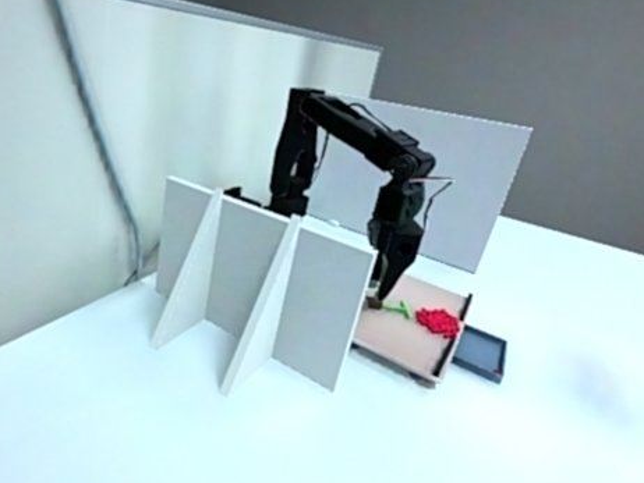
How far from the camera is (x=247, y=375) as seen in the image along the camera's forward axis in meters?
0.422

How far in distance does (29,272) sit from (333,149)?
57.7 cm

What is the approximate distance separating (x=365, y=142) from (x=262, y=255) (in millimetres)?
176

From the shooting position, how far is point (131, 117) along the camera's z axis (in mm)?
453

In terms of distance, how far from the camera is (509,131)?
0.724 metres

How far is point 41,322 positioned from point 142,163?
220mm

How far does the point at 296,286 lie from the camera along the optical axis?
0.431m

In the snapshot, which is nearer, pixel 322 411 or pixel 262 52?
pixel 322 411

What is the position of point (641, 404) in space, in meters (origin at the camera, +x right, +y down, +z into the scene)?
(0.316, 0.165, 0.579)

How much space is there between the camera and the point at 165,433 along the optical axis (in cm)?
34.4

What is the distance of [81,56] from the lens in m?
0.365

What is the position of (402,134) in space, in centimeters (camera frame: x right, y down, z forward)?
(7.9, -12.5, 52.1)

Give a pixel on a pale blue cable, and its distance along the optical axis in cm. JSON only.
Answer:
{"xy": [106, 149], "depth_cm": 42.3}

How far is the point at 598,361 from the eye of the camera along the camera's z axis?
0.642 metres

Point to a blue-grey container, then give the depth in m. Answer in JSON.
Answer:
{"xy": [485, 355], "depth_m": 0.580}

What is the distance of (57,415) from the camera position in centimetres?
32.3

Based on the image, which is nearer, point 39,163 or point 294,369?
point 39,163

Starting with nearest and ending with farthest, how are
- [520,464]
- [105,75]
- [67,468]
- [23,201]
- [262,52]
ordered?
[67,468] < [23,201] < [105,75] < [520,464] < [262,52]

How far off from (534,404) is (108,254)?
48.9 centimetres
